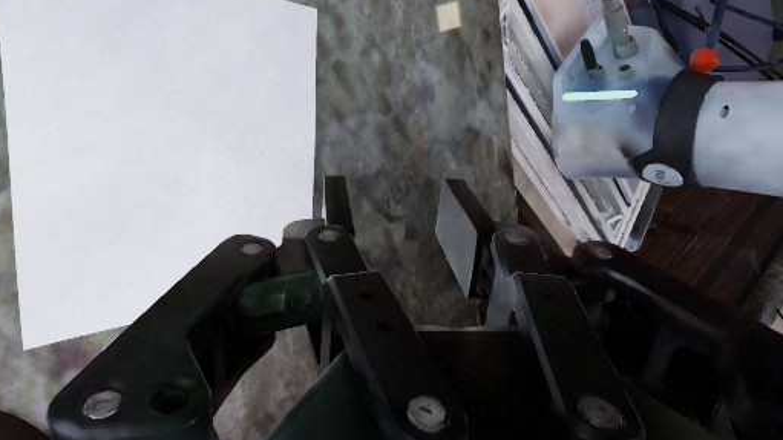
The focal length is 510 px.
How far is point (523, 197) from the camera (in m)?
0.669
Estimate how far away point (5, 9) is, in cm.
19.7
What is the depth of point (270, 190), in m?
0.281
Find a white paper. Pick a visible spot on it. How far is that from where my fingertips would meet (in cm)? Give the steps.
Where the fingertips would meet: pixel (390, 203), depth ≈ 17.4 cm
White paper: pixel (147, 74), depth ≈ 23.3 cm
Forward = object depth - fingertip depth = 23.3 - 17.4 = 5.9 cm
Right of the fingertips ≈ -10.3 cm
Down from the fingertips ≈ -5.3 cm
Distance = √(forward² + right² + down²) = √(5.9² + (-10.3)² + (-5.3)²) = 13.0 cm
